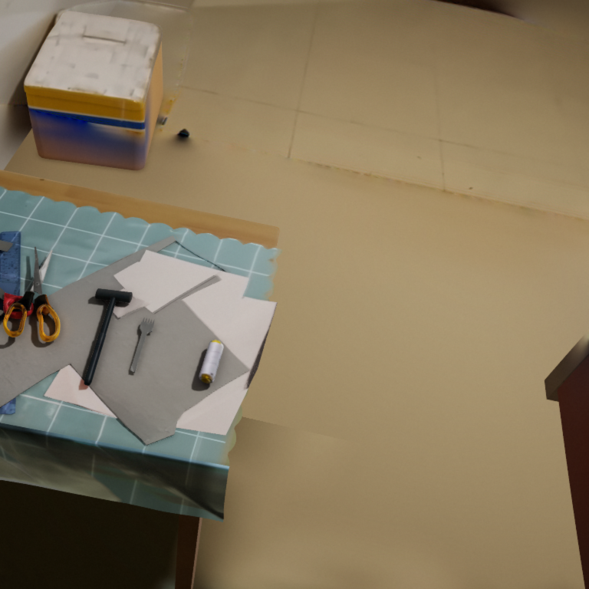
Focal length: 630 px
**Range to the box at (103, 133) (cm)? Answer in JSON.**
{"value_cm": 224}

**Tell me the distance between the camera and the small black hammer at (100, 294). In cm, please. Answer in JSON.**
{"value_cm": 92}

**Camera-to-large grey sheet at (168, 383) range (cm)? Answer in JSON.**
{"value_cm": 86}

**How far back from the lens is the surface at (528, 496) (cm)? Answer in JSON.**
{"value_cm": 175}

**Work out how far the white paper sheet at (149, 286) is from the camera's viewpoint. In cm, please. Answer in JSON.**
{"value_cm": 96}

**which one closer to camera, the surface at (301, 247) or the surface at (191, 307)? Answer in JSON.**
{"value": "surface at (191, 307)"}

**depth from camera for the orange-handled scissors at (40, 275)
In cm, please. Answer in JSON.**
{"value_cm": 93}

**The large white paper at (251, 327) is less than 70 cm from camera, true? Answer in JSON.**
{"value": false}

